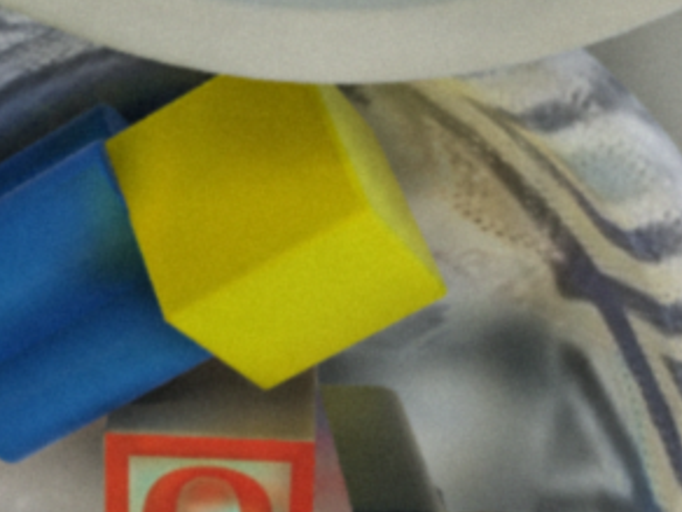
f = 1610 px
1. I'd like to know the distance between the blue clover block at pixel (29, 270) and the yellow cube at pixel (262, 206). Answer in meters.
0.034
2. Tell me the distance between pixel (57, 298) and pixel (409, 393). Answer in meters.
0.066
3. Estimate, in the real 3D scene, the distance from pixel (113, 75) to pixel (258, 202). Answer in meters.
0.040
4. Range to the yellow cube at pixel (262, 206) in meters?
0.201
